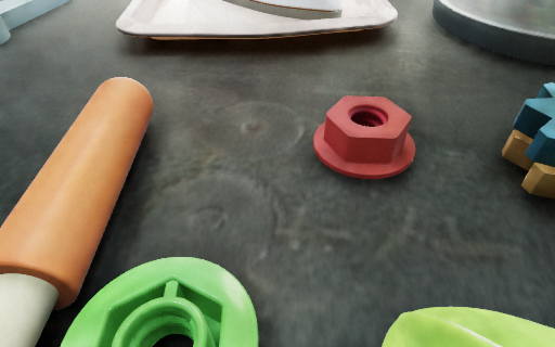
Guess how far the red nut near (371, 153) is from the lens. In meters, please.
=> roughly 0.103 m
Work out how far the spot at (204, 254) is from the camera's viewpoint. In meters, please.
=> roughly 0.087 m
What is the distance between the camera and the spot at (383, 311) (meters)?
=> roughly 0.075 m
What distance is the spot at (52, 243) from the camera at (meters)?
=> roughly 0.069 m
